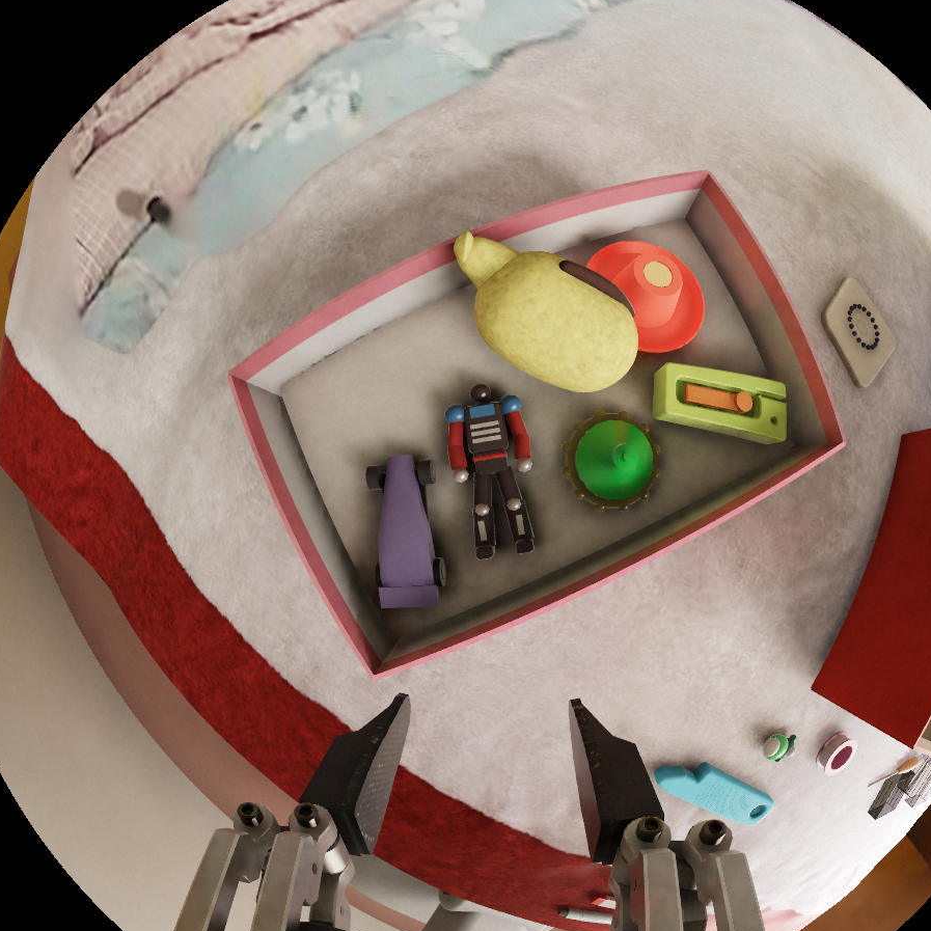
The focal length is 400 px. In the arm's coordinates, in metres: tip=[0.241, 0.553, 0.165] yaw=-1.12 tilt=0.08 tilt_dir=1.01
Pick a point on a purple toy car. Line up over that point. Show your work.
Purple toy car: at (419, 577)
Going straight down, the gripper lands at: (506, 603)
Error right in the image ≈ -0.035 m
Error up in the image ≈ 0.033 m
Image right, in the arm's axes = (cos(yaw), sin(yaw)) = (cos(-1.12), sin(-1.12)) = (0.436, -0.900)
Image up, in the arm's axes = (-sin(yaw), cos(yaw)) = (0.900, 0.436)
Move = error right × image right + error up × image up = -0.035 × (0.436, -0.900) + 0.033 × (0.900, 0.436) = (0.014, 0.046) m
Goal = tip + move = (0.241, 0.553) + (0.014, 0.046) = (0.255, 0.599) m
Length of the move = √(0.014² + 0.046²) = 0.048 m
Lined up before the move (within 0.02 m)? 0.048 ≥ 0.02, so no
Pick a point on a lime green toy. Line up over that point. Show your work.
Lime green toy: at (704, 401)
Going straight down, the gripper lands at: (506, 603)
Error right in the image ≈ 0.098 m
Error up in the image ≈ 0.115 m
Image right, in the arm's axes = (cos(yaw), sin(yaw)) = (cos(-1.12), sin(-1.12)) = (0.436, -0.900)
Image up, in the arm's axes = (-sin(yaw), cos(yaw)) = (0.900, 0.436)
Move = error right × image right + error up × image up = 0.098 × (0.436, -0.900) + 0.115 × (0.900, 0.436) = (0.146, -0.038) m
Goal = tip + move = (0.241, 0.553) + (0.146, -0.038) = (0.387, 0.515) m
Length of the move = √(0.146² + (-0.038)²) = 0.151 m
Lined up before the move (within 0.02 m)? 0.151 ≥ 0.02, so no
